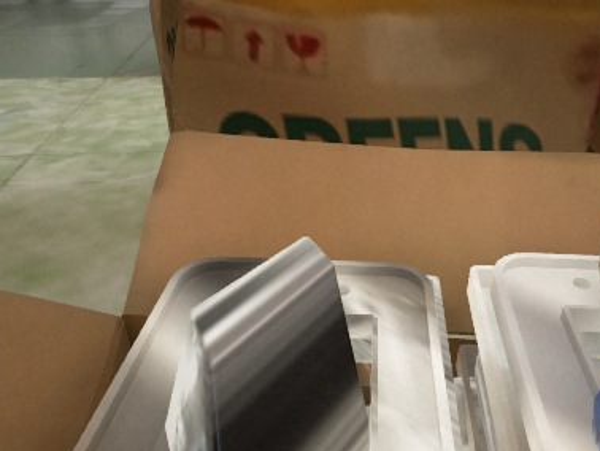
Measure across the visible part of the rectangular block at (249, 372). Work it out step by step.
Real size ≈ 2.9 cm
Edges: (177, 372), (357, 372)
Size in the image = 357 - 177 = 180 px
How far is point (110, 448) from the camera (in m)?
0.092
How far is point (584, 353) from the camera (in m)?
0.104
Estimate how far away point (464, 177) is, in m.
0.186
